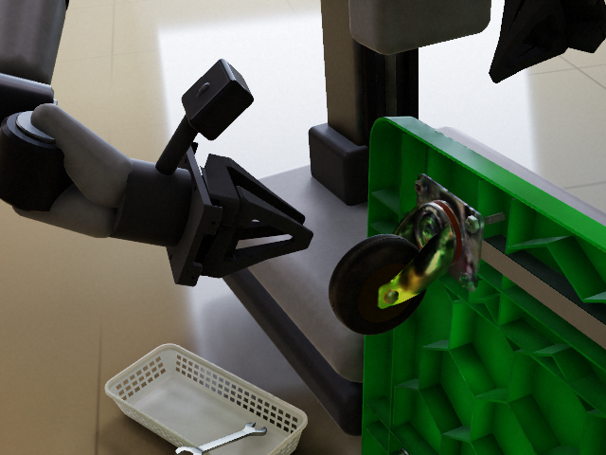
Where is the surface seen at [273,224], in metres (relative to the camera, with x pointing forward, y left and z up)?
(0.613, 0.021, 0.002)

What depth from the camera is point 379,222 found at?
897 millimetres

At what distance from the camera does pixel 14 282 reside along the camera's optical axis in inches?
59.73

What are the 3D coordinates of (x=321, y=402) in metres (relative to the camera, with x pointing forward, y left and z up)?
(1.089, -0.023, -0.221)

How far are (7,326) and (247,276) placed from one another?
0.429 metres

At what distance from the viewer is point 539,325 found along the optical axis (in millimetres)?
724

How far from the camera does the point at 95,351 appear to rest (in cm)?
132.7

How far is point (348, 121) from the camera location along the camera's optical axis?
1238 mm

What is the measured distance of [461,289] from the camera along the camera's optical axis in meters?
0.781

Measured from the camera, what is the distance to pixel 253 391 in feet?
3.779

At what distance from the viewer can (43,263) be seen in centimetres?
156.4

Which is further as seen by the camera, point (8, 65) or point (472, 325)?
point (472, 325)

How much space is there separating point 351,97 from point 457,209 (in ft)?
1.639

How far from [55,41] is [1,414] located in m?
0.712

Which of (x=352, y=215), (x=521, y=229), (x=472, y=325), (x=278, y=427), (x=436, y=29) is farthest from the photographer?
(x=352, y=215)

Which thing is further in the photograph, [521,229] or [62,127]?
[521,229]

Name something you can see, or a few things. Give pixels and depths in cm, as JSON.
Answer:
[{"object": "open end wrench", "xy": [246, 433], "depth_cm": 111.3}, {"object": "caster", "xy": [385, 288], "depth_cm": 74.1}, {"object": "white plastic basket", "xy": [184, 426], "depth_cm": 116.6}]

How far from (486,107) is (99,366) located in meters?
1.166
